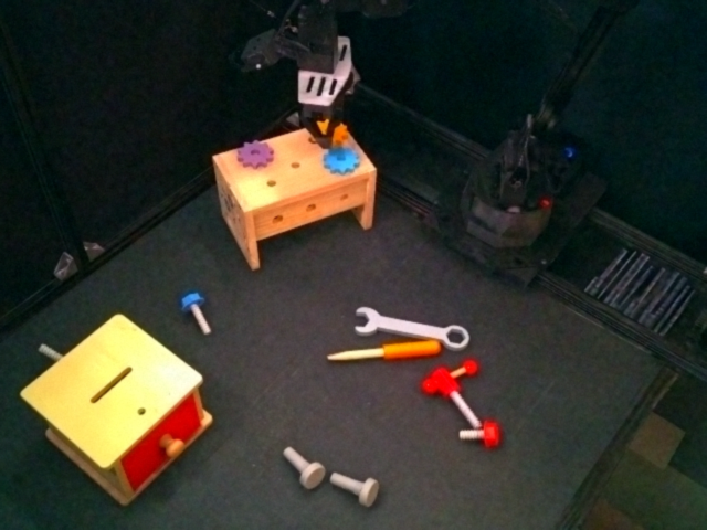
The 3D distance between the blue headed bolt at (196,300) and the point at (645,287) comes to 66.6 cm.
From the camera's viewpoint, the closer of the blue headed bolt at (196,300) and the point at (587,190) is the blue headed bolt at (196,300).
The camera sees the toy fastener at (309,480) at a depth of 91.2 cm.
